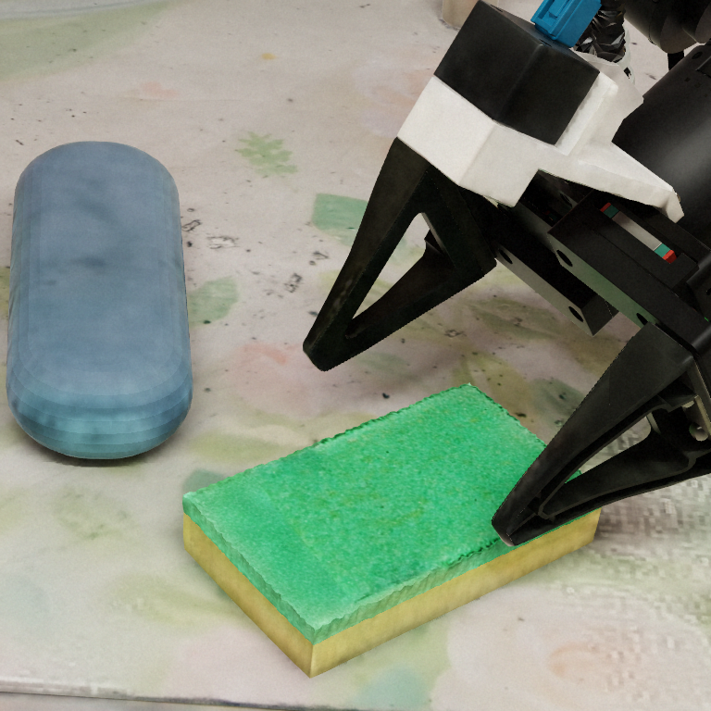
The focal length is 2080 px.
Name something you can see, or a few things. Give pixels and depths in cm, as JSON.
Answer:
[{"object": "green yellow cleaning sponge", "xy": [322, 573], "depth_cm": 61.6}, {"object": "blue-grey glasses case", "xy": [106, 323], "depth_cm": 68.1}]

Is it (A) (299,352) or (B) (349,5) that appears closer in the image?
(A) (299,352)

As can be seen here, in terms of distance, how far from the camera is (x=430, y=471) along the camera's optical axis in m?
0.658

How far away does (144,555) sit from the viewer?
647mm

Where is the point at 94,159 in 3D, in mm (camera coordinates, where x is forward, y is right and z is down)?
(763, -96, -72)

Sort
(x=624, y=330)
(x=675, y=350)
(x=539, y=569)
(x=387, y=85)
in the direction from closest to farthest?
(x=675, y=350), (x=539, y=569), (x=624, y=330), (x=387, y=85)

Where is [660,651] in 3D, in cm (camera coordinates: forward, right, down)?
(63.2, 9.3, 9.0)

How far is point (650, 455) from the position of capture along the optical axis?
0.641 m

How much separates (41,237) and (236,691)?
0.195 metres

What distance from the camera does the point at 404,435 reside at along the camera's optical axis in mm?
672

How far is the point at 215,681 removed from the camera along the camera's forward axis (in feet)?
1.987

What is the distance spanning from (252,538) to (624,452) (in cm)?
11.8

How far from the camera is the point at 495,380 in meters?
0.736

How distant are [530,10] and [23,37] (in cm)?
23.7

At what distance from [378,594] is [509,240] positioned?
144 millimetres

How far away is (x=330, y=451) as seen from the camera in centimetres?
66.1

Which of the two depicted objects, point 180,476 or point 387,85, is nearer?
point 180,476

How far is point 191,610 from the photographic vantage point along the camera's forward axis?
0.629m
